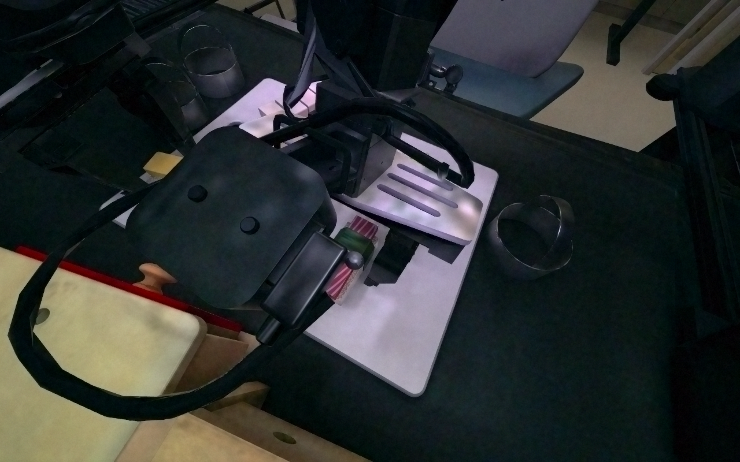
[INFO] sensor-to-biscuit cutter at [494, 250] distance (centimetres): 26.7
[INFO] the spot at pixel [420, 116] camera range (centimetres): 7.9
[INFO] nearer item, the spot at pixel [393, 433] vs the spot at pixel [45, 44]: spot at pixel [45, 44]
[INFO] the biscuit cutter at [494, 250]–the spot at pixel [420, 116] distance (centimetres): 22.6
[INFO] the spot at pixel [597, 142] camera range (centimetres): 38.4
[INFO] closest to lens, the spot at pixel [148, 164] or the spot at pixel [120, 56]: spot at pixel [120, 56]
[INFO] lens-to-spot at pixel [290, 394] distance (centimetres): 21.0
